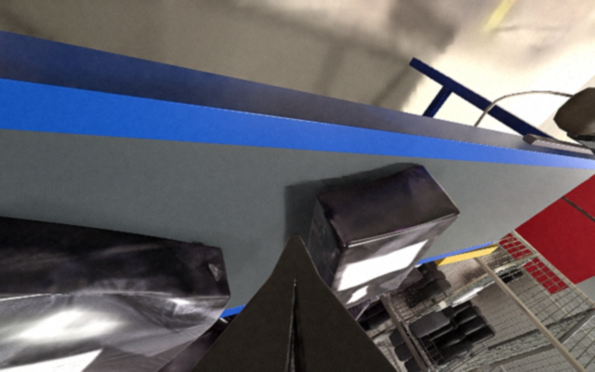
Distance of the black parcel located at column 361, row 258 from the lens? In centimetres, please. 36.3 cm
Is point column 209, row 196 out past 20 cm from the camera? yes
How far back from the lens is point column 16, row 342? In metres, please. 0.221 m
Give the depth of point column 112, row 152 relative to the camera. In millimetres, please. 234 mm
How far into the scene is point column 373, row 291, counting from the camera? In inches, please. 21.1 in
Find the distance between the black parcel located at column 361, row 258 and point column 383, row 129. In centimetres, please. 19.1 cm
